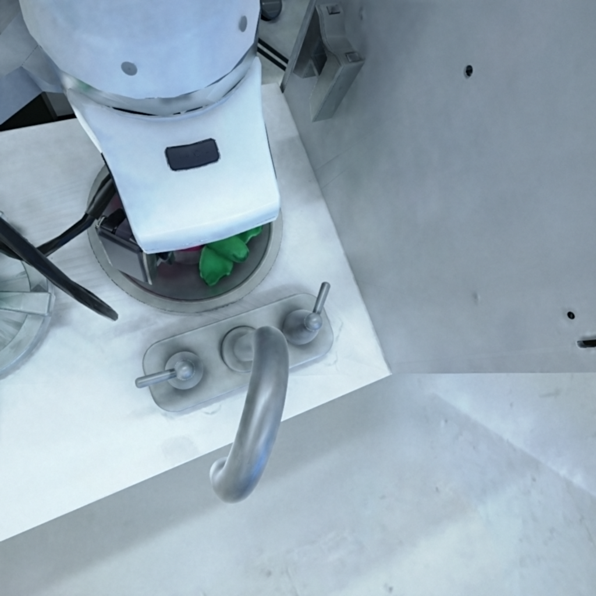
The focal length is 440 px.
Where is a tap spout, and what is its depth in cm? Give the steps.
Pixel: (270, 365)
Edge pixels: (235, 503), (267, 325)
Apparent span = sqrt((267 - 235)**2 + (503 - 325)**2) = 181 px
Actual span ~ 9.3 cm
Distance = focal length * actual span / apparent span = 440 * 9.3 / 181 = 22.6 cm
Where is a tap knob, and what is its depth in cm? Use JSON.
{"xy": [191, 370], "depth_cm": 30.1}
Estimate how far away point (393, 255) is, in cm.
33.8
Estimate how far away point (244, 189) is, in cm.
18.4
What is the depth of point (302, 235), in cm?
40.9
